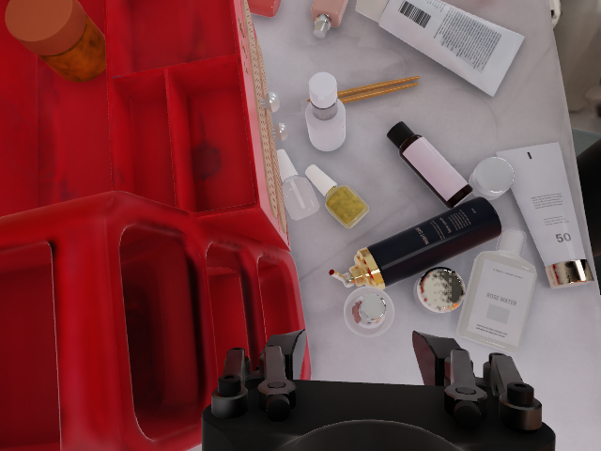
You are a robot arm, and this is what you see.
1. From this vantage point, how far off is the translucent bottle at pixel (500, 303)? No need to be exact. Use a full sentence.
The translucent bottle at pixel (500, 303) sits 40 centimeters from the camera.
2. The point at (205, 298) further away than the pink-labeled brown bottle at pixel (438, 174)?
no
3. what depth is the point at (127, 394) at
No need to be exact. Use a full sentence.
Measured from the camera, the point at (127, 394) is 19 centimeters away.
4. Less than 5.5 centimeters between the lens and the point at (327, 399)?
no
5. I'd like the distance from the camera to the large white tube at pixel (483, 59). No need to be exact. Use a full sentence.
From where the picture was taken, the large white tube at pixel (483, 59) is about 47 centimeters away.
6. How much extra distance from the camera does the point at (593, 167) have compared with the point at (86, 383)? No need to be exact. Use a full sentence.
Along the depth axis, the point at (593, 167) lies beyond the point at (86, 383) by 30 centimeters.
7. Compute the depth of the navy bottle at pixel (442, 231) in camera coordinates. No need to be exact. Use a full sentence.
The navy bottle at pixel (442, 231) appears at a camera distance of 40 centimeters.
